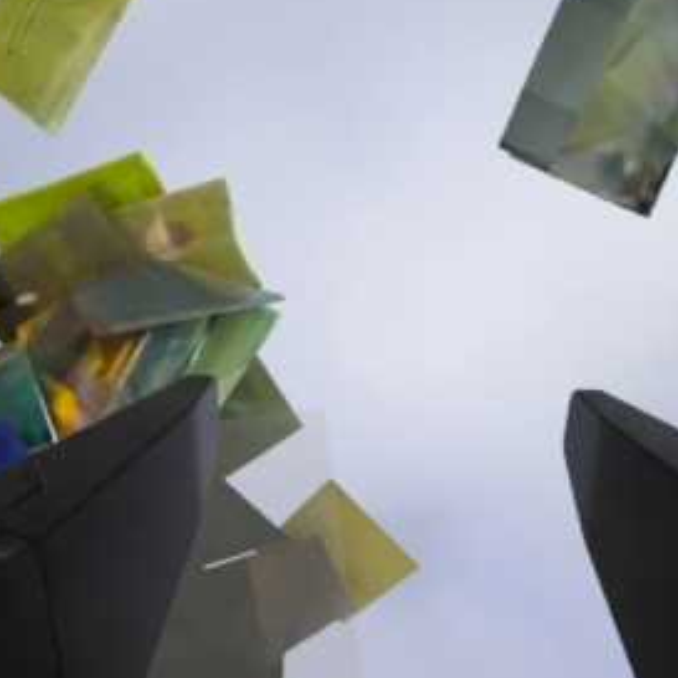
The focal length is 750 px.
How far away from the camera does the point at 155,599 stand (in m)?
0.087

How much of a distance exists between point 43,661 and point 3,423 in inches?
4.94

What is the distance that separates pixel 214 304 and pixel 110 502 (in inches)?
3.88

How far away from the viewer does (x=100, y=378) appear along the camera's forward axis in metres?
0.173

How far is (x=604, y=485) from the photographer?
0.094 m

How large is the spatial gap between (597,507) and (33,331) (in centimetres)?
13.3

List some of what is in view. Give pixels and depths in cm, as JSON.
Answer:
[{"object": "grey-green flat rectangle", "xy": [627, 31], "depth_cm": 15.4}]

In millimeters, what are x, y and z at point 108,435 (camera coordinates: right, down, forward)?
(-26, 11, 83)

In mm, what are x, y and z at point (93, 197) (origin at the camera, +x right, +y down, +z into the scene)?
(-57, -33, 171)

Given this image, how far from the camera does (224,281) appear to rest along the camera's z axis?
16.7cm

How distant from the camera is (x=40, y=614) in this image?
0.201 ft

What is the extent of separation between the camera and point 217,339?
174 millimetres

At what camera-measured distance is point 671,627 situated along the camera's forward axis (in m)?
0.080

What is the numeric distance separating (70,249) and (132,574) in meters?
0.109

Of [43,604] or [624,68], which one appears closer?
[43,604]

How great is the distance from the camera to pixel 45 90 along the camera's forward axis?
16.6cm

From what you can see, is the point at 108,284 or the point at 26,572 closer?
the point at 26,572
